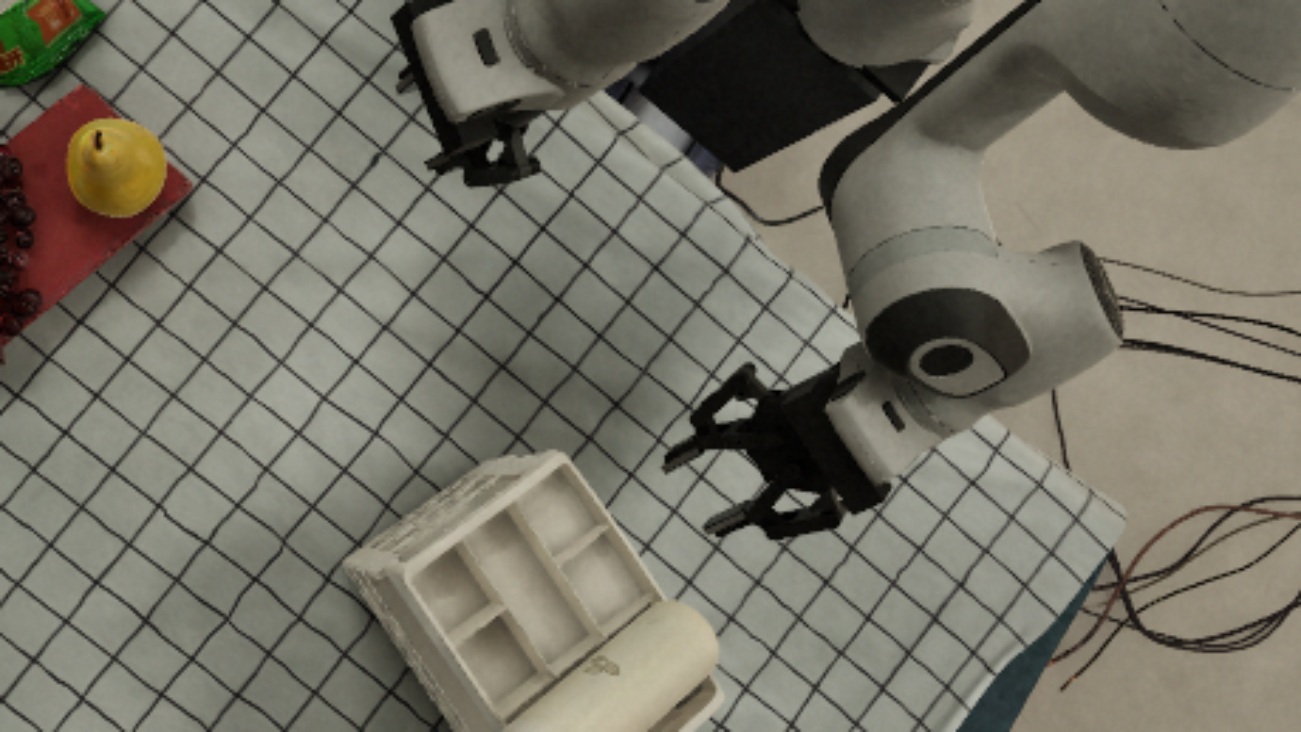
Input: Quick check: width of the yellow pear, in millimetres? Digits only.
Output: 73
Input: If I'm looking through this camera, how far away is the cream-white cylinder at <606, 727>, in millimetres? Digits only.
Output: 1063
Input: Please report the distance between the lens and the yellow pear. (in millimetres) Digits only.
Output: 1178
